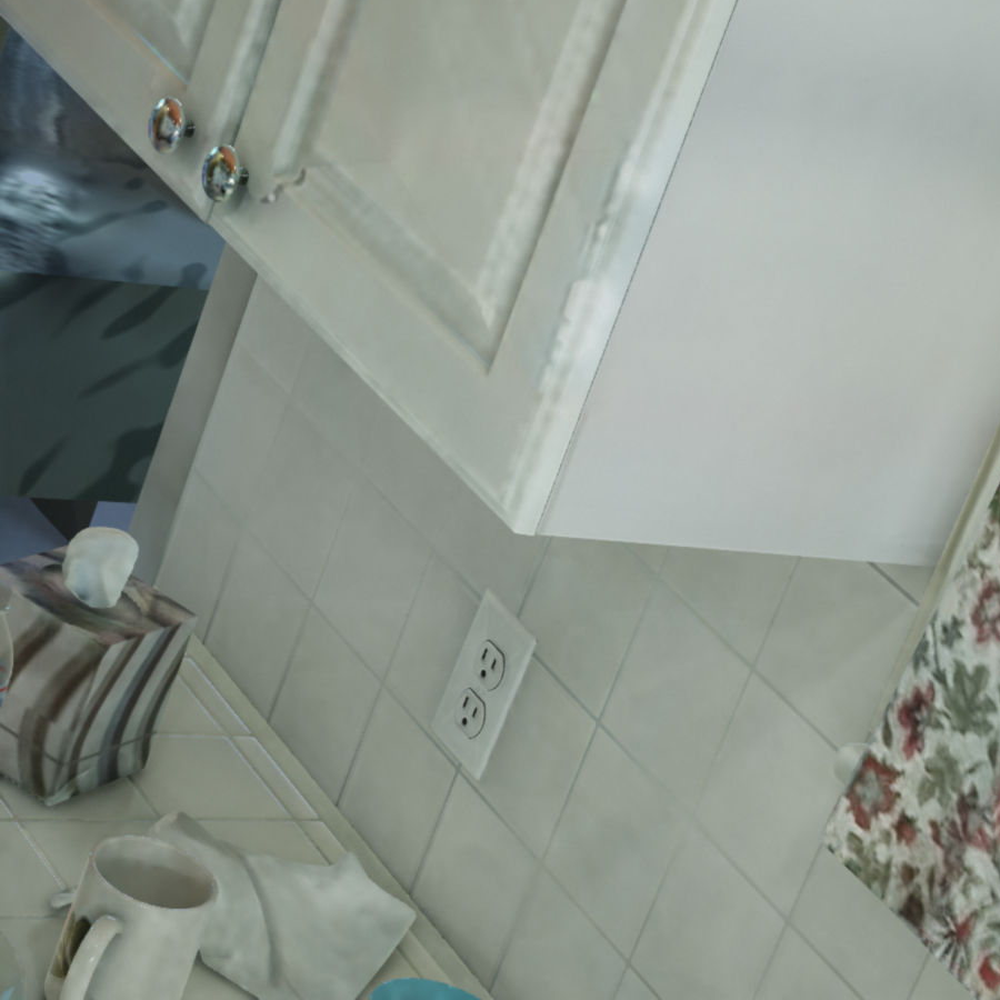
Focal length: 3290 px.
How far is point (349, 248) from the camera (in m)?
1.848
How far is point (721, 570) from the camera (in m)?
2.059
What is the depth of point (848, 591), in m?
1.965
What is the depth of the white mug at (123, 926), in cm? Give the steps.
True size ≈ 8.2 cm
Endpoints: (70, 908), (196, 952)
Size in the image = √((196 - 70)² + (952 - 908)²) = 133 px
Depth = focal length × true size / size in the image = 3290 × 8.2 / 133 = 202.8 cm
